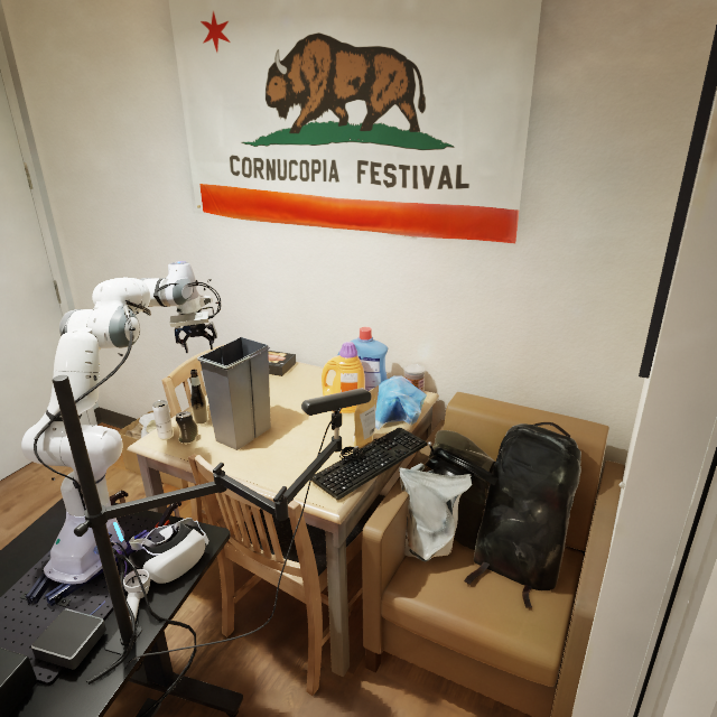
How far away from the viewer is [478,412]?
2217mm

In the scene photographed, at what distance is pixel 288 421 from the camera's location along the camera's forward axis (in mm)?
2288

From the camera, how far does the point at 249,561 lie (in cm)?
207.3

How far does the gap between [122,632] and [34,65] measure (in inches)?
109.07

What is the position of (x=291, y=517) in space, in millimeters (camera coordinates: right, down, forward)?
(-199, 472, 1708)

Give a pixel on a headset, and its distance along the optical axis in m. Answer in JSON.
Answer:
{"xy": [160, 565], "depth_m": 1.526}

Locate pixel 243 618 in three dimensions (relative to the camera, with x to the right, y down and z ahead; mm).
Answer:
(-475, 1078, 2372)

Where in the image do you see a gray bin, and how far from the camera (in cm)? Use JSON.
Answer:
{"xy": [233, 385], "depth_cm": 199.5}

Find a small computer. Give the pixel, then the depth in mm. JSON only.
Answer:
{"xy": [68, 653], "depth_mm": 1322}

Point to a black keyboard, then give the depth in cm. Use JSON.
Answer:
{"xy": [346, 471], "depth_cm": 194.8}

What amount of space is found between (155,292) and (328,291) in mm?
860

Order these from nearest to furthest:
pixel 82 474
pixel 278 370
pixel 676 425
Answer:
pixel 676 425
pixel 82 474
pixel 278 370

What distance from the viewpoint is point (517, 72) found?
6.183ft

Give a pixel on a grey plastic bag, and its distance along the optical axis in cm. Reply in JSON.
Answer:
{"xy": [430, 529], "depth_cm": 201.1}

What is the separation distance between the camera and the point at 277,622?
2355mm

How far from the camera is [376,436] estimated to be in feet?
7.169

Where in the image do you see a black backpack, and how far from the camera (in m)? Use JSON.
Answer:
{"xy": [509, 534], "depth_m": 1.960}

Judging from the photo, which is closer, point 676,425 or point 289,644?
point 676,425

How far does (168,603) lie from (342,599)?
666 millimetres

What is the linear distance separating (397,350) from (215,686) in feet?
4.786

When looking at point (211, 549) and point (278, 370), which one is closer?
point (211, 549)

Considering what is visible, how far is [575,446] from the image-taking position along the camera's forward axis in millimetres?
1958

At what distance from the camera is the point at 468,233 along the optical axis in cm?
216.9
